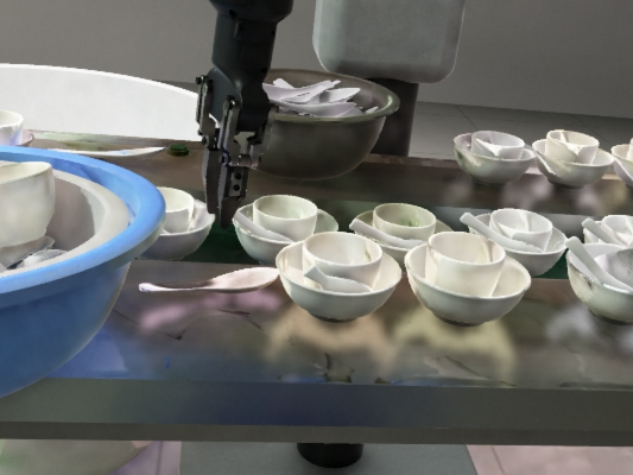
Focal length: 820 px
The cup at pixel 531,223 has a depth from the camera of 95.4 cm.
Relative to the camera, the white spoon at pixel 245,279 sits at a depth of 76.4 cm.
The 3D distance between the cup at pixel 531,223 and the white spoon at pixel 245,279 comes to 37.5 cm.
